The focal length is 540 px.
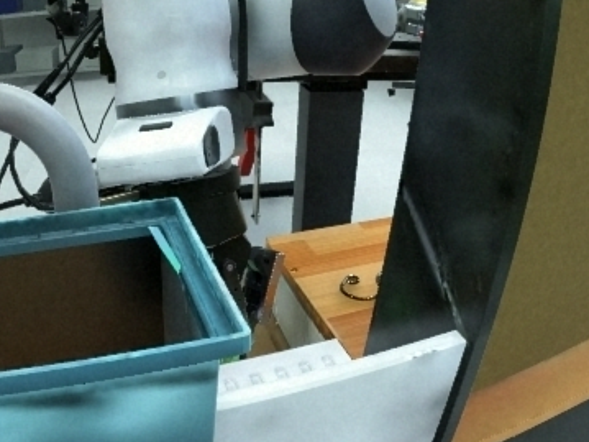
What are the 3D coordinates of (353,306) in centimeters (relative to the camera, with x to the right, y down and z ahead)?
(4.9, 7.0, 44.0)

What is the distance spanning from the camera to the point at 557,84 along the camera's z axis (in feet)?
0.81

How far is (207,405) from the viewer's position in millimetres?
154

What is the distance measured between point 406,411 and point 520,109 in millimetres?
157

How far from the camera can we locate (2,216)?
67.07 inches

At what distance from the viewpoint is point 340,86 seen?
751mm

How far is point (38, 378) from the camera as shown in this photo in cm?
12.1

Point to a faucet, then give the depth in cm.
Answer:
(43, 128), 19.7 cm

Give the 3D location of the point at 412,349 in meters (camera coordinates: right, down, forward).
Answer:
(0.057, 0.061, 0.247)

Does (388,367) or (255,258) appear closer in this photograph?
(388,367)

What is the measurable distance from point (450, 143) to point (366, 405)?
13.0 cm

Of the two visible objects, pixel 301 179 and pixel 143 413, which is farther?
pixel 301 179

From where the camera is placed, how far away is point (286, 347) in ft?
1.67

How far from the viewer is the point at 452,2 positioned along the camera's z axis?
23.0 cm

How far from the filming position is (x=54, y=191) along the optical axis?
0.21 metres

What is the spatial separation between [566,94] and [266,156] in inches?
81.61

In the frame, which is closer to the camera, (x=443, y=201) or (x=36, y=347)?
(x=36, y=347)

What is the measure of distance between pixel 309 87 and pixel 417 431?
0.55 metres
